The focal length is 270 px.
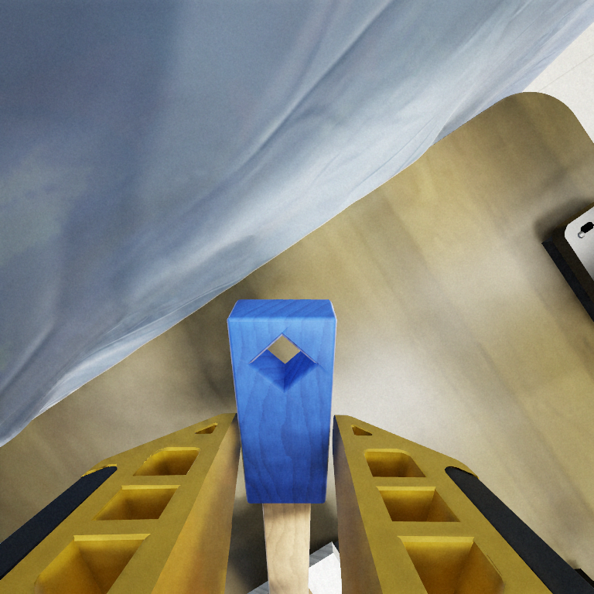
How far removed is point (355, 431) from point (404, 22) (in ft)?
0.35

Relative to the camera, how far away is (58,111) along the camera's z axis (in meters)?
0.02

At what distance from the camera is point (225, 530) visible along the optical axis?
68mm

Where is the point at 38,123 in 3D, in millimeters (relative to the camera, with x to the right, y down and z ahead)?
(-16, -11, 17)

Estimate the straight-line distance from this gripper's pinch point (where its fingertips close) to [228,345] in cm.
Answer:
14.8

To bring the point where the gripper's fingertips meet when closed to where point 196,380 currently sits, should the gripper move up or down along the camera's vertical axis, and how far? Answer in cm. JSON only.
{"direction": "down", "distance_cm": 2.6}

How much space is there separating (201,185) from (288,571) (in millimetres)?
136

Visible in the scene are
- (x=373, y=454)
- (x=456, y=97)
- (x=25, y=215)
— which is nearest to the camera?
(x=25, y=215)

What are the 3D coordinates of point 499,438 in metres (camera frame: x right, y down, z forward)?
(0.168, 0.117, 0.226)

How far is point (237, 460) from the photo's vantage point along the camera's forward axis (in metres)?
0.08

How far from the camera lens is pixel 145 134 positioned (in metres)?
0.03

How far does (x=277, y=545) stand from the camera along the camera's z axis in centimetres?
9.7

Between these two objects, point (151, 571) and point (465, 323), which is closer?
point (151, 571)

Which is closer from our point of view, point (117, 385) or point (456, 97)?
point (456, 97)

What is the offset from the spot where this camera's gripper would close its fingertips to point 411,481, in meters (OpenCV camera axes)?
(0.026, -0.008, -0.036)

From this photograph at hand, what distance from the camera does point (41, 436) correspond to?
0.23 metres

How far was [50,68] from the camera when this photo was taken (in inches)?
0.61

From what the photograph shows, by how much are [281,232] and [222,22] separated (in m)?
0.17

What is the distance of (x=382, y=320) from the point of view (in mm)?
226

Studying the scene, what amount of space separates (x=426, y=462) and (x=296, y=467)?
0.04 metres

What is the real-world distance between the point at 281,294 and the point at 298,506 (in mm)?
155

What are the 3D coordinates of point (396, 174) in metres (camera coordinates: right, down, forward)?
(0.079, -0.098, 0.218)

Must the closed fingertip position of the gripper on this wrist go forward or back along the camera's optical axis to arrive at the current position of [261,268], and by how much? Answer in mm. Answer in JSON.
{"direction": "forward", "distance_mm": 137}

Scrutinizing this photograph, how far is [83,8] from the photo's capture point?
1.5 cm

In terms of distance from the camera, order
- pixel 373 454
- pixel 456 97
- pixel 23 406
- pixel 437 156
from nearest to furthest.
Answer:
pixel 373 454, pixel 23 406, pixel 456 97, pixel 437 156

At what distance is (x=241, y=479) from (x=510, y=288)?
0.27 metres

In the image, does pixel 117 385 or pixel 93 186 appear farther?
pixel 117 385
